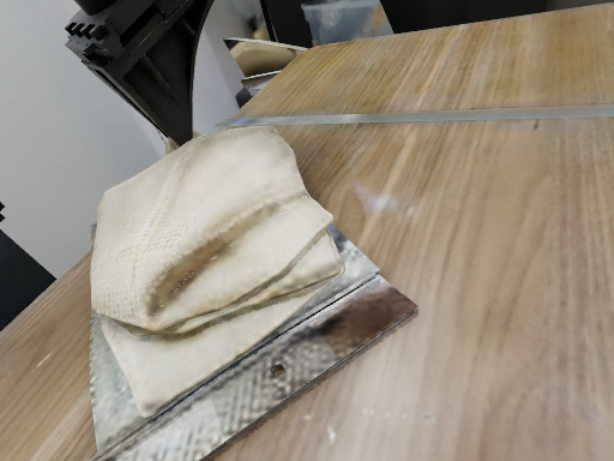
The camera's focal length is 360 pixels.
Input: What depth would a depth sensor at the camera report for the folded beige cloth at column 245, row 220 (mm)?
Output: 181
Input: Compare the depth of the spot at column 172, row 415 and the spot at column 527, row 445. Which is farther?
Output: spot at column 172, row 415
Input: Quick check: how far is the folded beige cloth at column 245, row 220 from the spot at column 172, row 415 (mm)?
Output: 95
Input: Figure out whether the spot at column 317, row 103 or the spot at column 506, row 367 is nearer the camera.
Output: spot at column 506, row 367
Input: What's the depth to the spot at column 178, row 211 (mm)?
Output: 199
